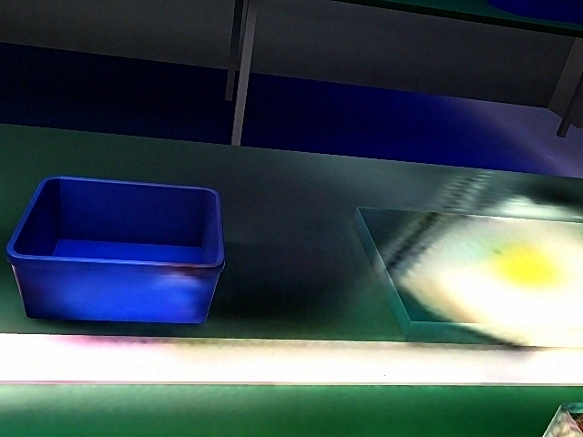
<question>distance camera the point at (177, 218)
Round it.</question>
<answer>20 inches</answer>
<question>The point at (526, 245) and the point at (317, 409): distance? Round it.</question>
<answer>13 inches</answer>
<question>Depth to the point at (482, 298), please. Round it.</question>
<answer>19 inches</answer>
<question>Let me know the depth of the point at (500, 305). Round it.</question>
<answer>19 inches</answer>
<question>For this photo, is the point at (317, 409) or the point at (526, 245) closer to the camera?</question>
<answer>the point at (317, 409)</answer>
